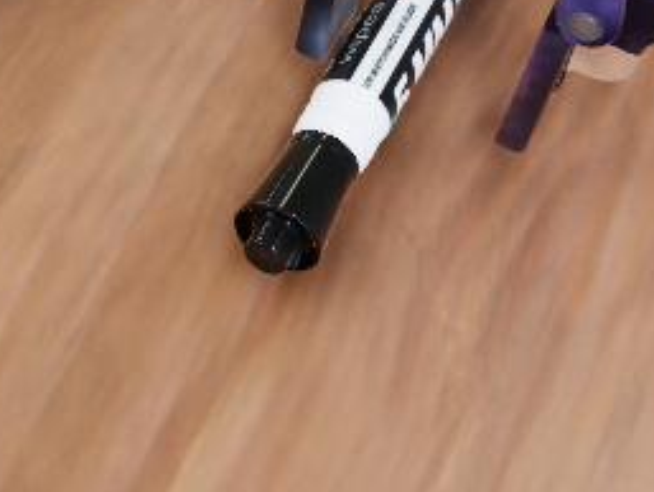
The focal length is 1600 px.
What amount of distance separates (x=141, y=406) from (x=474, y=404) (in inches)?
2.47

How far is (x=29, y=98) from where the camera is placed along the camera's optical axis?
1.077 feet

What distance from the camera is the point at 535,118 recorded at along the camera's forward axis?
0.319m

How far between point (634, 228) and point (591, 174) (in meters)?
0.015

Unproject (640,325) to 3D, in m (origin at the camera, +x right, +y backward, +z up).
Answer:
(0.062, -0.323, -0.016)

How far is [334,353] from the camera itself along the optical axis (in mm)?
307

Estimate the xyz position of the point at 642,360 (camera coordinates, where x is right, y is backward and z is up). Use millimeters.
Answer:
(62, -318, -22)

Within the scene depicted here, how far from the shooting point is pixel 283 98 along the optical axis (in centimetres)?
34.0

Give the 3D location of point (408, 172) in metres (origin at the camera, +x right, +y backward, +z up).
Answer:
(0.017, -0.334, 0.015)

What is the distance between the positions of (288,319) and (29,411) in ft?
0.172

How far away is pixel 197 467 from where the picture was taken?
289 millimetres

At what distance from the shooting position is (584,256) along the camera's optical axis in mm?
330

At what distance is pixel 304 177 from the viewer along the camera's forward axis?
307 millimetres

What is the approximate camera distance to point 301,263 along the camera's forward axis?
1.029 ft

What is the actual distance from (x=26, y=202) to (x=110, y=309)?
29mm

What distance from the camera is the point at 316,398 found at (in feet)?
0.988
